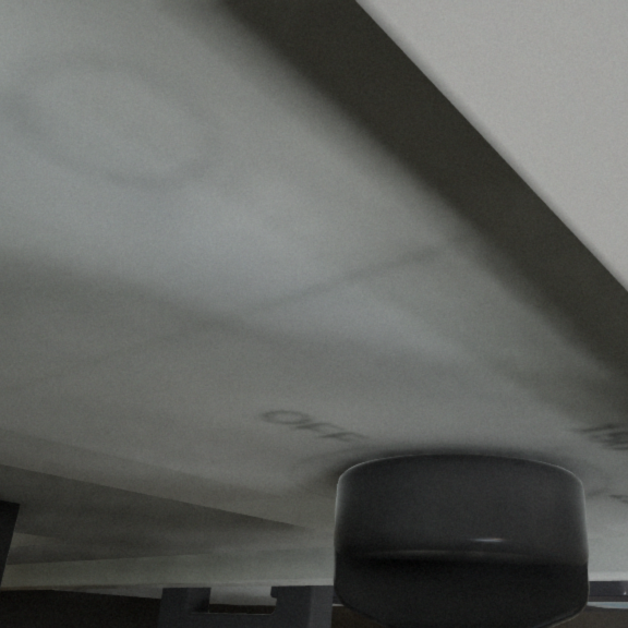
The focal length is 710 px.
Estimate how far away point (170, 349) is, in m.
0.068
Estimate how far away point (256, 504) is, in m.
0.146
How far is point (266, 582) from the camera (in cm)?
23.1
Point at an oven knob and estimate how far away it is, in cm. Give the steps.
Pixel: (431, 541)
Edges: (333, 540), (588, 540)
Size in pixels = 588 − 333 = 255 px
Actual size ≈ 3.6 cm
Depth = focal length × actual size / size in pixels = 710 × 3.6 / 255 = 10.0 cm
